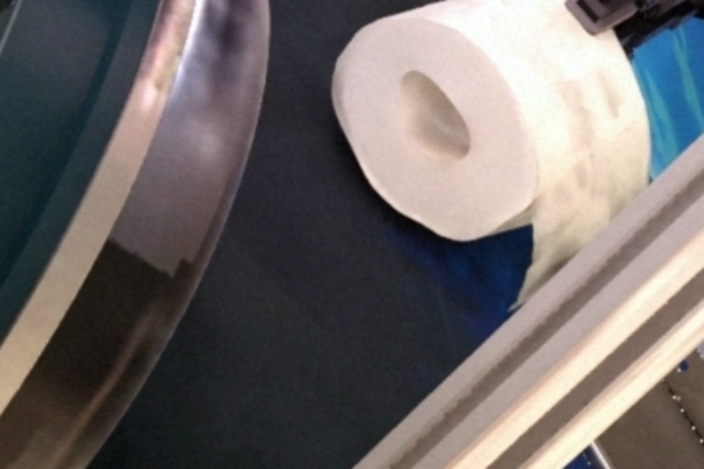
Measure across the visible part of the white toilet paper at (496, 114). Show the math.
Real size ≈ 12.4 cm
Edge pixels: (397, 210), (584, 31)
Apparent size = √((584 − 397)² + (210 − 31)²) = 259 px
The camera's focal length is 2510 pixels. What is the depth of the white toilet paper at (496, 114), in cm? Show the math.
Depth = focal length × real size ÷ apparent size = 2510 × 12.4 ÷ 259 = 120.2 cm
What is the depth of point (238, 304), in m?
1.048
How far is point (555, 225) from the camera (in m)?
1.135
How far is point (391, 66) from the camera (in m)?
1.151
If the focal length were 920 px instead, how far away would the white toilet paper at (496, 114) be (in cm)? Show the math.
Depth = focal length × real size ÷ apparent size = 920 × 12.4 ÷ 259 = 44.0 cm
